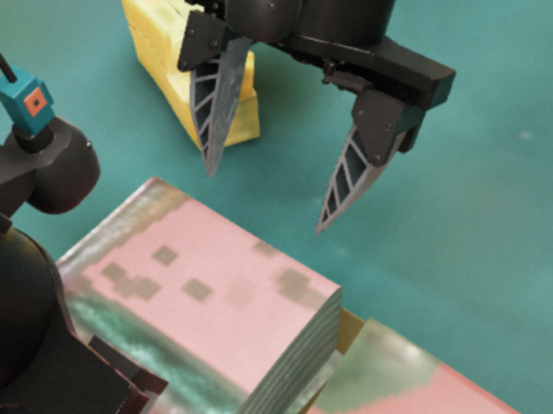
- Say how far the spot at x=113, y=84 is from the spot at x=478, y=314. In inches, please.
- 14 inches.
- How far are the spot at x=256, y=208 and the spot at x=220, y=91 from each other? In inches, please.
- 9 inches.
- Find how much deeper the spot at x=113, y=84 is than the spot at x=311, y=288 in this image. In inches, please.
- 12 inches.
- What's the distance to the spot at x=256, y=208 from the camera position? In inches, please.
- 27 inches.
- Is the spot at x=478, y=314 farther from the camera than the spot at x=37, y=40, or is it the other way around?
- The spot at x=37, y=40.
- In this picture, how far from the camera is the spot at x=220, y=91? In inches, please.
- 19 inches.
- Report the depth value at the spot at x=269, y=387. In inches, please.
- 18 inches.
